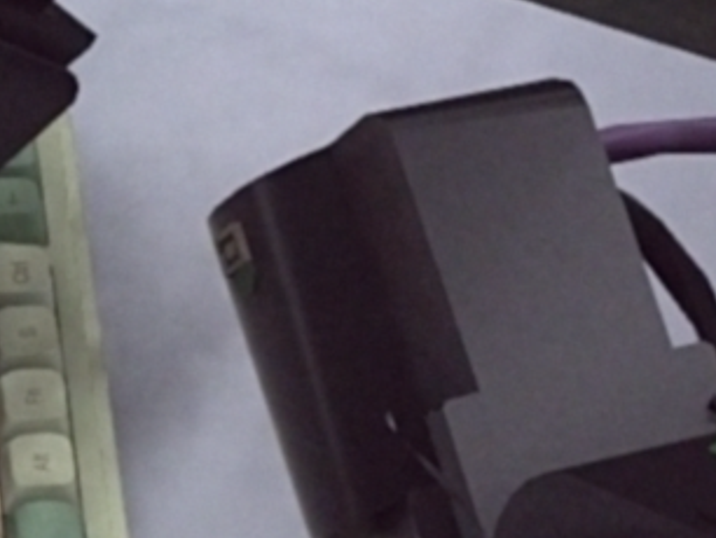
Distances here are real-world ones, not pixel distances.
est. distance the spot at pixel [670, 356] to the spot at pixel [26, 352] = 0.4 metres
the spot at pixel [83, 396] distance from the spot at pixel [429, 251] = 0.4 metres
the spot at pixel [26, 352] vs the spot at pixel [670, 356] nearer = The spot at pixel [670, 356]
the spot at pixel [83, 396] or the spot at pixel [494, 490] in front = The spot at pixel [494, 490]
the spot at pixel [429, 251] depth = 0.8 metres
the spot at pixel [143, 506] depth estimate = 1.2 metres
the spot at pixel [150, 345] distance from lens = 1.3 metres
